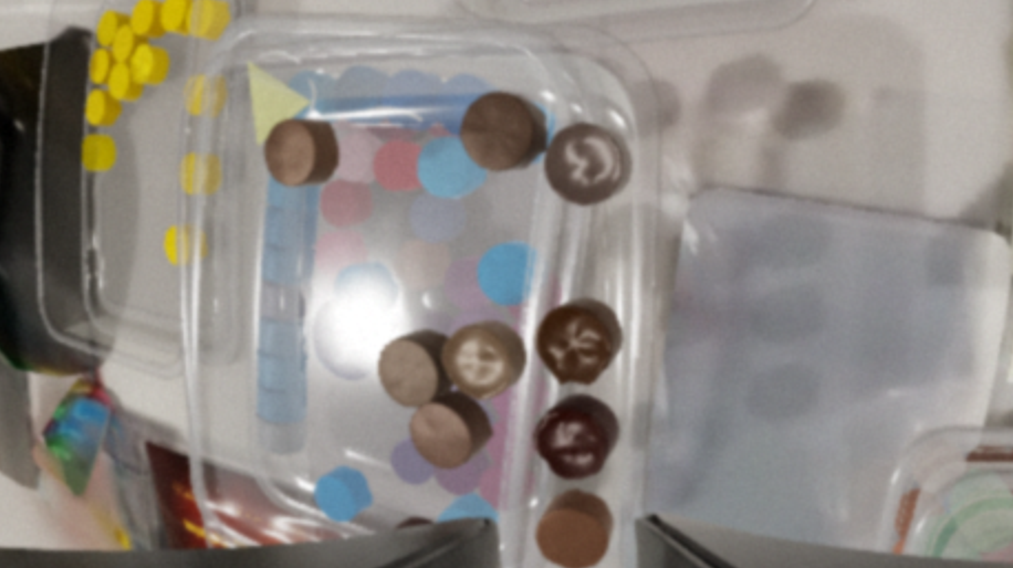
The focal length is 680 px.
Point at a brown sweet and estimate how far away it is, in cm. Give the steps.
Pixel: (589, 429)
Edge pixels: (550, 408), (603, 461)
Size in pixels = sqrt((603 - 550)**2 + (461 - 408)**2) = 75 px
Real size ~ 1.7 cm
Depth = focal length * real size / size in pixels = 680 * 1.7 / 75 = 15.4 cm
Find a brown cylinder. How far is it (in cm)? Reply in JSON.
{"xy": [310, 153], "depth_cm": 15.9}
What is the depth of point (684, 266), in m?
0.214
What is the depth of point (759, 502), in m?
0.209
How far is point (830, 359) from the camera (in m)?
0.203
